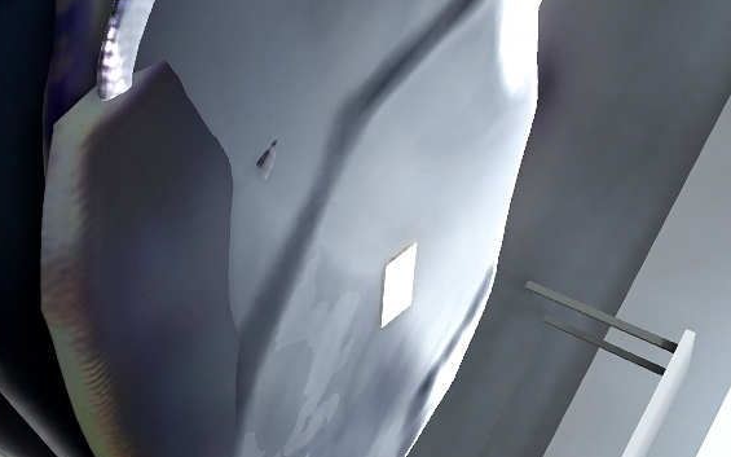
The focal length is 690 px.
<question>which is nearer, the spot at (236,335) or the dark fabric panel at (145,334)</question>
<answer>The dark fabric panel at (145,334).</answer>
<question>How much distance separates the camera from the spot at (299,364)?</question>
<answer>23.3 cm.</answer>
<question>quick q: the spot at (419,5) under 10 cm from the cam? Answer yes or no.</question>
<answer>No.</answer>
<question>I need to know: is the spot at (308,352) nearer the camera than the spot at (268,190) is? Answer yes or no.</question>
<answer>No.</answer>
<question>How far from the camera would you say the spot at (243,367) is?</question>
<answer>21.1 cm.</answer>
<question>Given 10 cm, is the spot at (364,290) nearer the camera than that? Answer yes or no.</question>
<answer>No.</answer>
